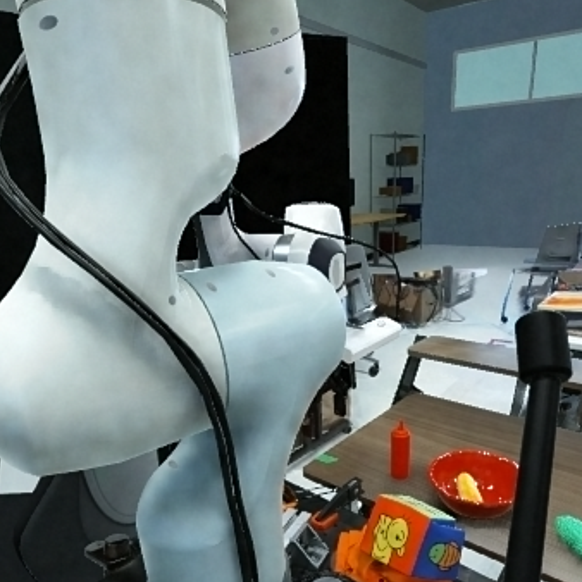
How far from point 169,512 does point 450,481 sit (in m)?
0.64

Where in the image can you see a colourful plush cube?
[414,534]

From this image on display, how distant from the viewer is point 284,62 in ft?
1.59

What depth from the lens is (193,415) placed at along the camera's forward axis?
0.30m

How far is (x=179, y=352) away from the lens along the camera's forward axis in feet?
0.89

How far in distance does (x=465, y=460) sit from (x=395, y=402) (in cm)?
34.6

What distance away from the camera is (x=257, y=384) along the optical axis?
320mm

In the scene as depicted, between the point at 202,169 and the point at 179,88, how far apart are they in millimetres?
39

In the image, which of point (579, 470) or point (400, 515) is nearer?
point (400, 515)

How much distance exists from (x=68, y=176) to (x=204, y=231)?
0.34m

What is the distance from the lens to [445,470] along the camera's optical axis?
827mm

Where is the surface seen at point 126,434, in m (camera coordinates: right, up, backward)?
(-0.092, -0.082, -0.274)

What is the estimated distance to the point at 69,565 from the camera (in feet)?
2.62

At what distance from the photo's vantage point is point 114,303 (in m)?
0.27

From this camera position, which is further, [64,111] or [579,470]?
[579,470]

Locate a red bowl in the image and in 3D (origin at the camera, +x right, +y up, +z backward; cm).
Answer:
(501,489), at (36.2, -34.3, -79.1)

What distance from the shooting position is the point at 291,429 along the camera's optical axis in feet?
1.13

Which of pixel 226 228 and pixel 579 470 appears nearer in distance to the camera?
pixel 226 228

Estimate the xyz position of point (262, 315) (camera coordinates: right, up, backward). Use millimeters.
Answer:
(-18, -19, -325)
